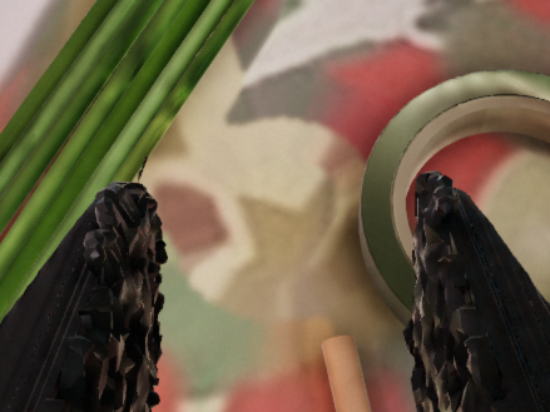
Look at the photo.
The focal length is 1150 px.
the point at (138, 326) depth value ... 11 cm.
the green tape roll near (391, 236) range from camera ... 23 cm.
depth at the point at (6, 203) ... 25 cm.
